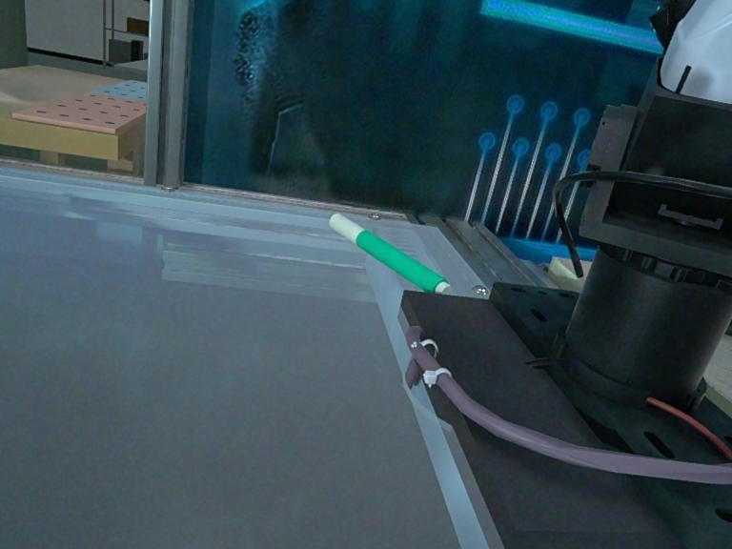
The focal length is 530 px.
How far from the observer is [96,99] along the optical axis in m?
0.62

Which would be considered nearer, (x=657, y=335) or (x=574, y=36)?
(x=657, y=335)

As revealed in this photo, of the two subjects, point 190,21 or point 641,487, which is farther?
point 190,21

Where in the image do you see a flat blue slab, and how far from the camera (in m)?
(130, 86), 0.771 m

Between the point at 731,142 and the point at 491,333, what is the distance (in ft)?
0.47

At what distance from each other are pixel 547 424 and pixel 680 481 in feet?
0.17

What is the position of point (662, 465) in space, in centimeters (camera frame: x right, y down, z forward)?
(10.3, 6.6, 18.4)

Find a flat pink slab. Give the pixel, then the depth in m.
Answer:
(105, 120), 0.518 m

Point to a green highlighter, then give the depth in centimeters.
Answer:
[405, 262], 37.3 centimeters

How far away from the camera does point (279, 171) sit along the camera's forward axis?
52.0cm

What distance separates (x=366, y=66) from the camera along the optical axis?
0.49 metres

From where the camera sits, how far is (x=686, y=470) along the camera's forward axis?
182mm

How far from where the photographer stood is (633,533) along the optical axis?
0.18 metres

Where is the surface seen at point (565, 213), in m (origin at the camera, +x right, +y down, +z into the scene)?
(0.217, -0.066, 0.578)

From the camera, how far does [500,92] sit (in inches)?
20.34

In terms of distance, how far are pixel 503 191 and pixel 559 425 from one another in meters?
0.37

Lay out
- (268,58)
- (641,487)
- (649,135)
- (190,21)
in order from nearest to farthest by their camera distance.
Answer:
(641,487) < (649,135) < (190,21) < (268,58)

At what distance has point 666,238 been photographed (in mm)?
227

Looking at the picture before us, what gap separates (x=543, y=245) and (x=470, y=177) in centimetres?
12.0

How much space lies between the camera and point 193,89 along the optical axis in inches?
18.91
